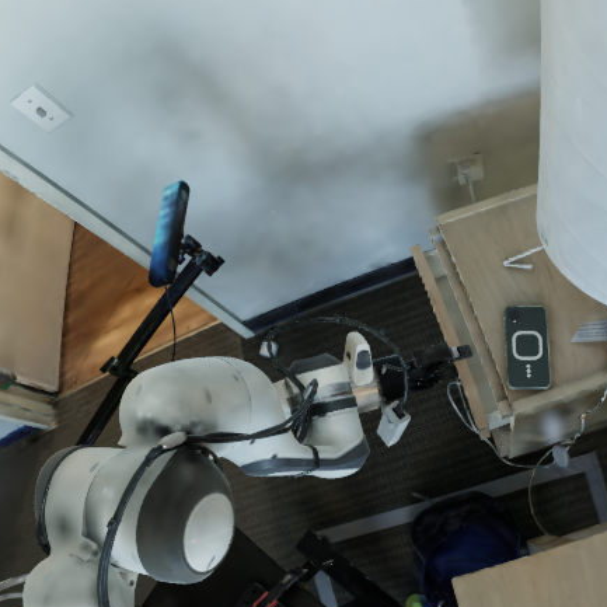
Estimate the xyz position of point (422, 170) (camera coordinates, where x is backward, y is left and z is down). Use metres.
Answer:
(-1.356, -0.287, -0.343)

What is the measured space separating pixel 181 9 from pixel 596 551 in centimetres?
105.9

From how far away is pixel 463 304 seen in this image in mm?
978

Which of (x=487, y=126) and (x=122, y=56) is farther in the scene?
(x=487, y=126)

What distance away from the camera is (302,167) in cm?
125.8

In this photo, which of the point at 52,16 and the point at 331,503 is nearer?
the point at 52,16

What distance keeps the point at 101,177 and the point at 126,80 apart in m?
0.25

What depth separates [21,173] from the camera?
995 millimetres

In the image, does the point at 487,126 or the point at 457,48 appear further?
the point at 487,126

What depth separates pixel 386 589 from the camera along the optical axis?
1.44 metres

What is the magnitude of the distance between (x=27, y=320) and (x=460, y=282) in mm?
1756

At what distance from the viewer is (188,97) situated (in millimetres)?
997

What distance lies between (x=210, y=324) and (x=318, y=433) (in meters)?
1.28

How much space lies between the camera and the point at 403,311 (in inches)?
69.20

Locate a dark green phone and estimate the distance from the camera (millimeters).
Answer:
[520,376], 852 millimeters

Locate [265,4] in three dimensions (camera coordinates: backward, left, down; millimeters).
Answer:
(-858, 67, -511)

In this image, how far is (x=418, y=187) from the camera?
4.644 ft

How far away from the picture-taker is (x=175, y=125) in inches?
41.31
